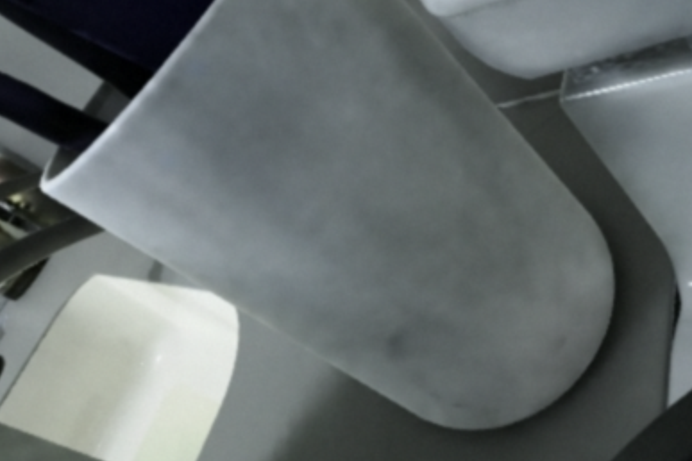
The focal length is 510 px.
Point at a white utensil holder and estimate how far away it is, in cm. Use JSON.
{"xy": [299, 158], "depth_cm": 12.2}
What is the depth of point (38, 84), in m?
0.591
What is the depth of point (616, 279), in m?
0.199
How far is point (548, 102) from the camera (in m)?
0.281
